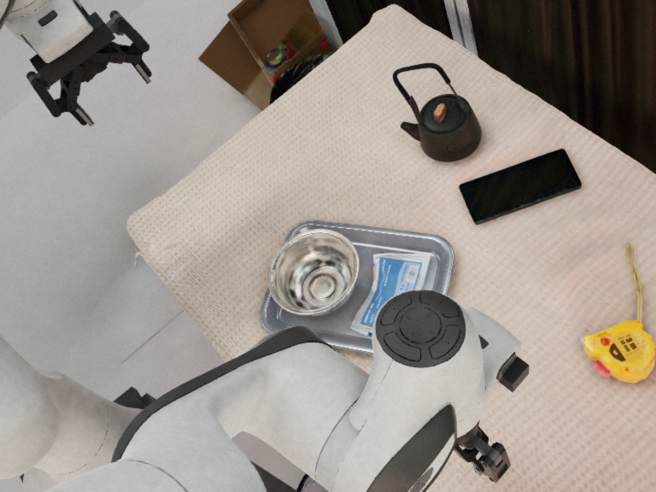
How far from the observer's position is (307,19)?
2.49 m

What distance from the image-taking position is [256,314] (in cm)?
119.3

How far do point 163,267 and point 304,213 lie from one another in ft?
0.80

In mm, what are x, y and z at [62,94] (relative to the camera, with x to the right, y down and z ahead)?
(-332, -190, 1014)

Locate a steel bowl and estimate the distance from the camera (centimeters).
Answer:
(325,278), 118.2 centimeters

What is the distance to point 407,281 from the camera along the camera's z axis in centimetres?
112.9

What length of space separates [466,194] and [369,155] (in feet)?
0.60

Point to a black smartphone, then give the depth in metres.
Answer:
[481,193], 1.165 metres

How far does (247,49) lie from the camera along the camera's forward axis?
8.226 ft

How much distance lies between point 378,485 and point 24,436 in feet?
1.23

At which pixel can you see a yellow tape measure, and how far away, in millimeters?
[623,347], 977 millimeters

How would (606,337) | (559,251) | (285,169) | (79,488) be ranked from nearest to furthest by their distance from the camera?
(79,488) < (606,337) < (559,251) < (285,169)

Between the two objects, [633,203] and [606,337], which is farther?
[633,203]

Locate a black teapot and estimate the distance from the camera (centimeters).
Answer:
(451,146), 118.1 centimeters

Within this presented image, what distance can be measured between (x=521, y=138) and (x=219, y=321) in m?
0.53

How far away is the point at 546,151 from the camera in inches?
46.29

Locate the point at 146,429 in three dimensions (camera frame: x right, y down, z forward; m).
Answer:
(-0.112, 0.113, 0.499)

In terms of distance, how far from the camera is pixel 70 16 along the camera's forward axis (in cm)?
86.3

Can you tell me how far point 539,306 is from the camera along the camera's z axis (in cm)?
106.7

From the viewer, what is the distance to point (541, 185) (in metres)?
1.14

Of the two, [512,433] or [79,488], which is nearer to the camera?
[79,488]
